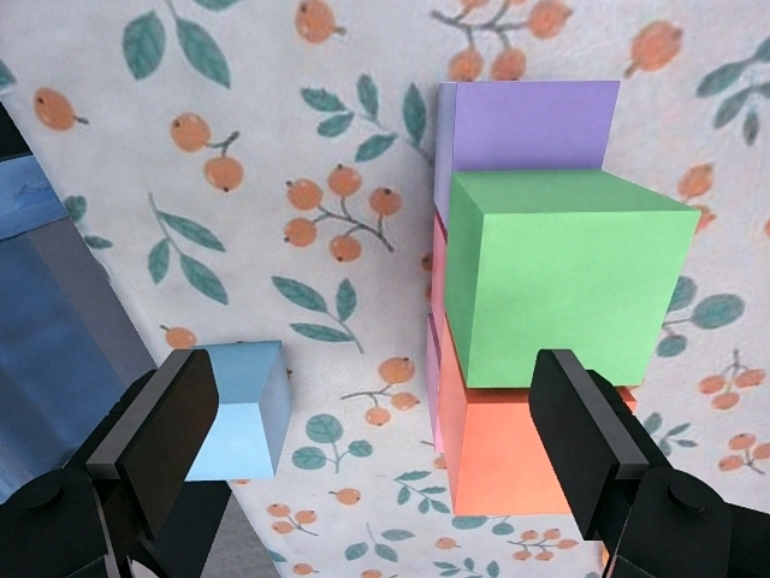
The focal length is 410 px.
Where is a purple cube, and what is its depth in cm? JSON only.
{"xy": [580, 121], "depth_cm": 18.4}
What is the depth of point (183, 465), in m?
0.09
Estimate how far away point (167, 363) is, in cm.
9.7
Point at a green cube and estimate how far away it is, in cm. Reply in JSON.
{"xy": [531, 272], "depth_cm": 14.1}
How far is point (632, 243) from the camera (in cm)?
13.6
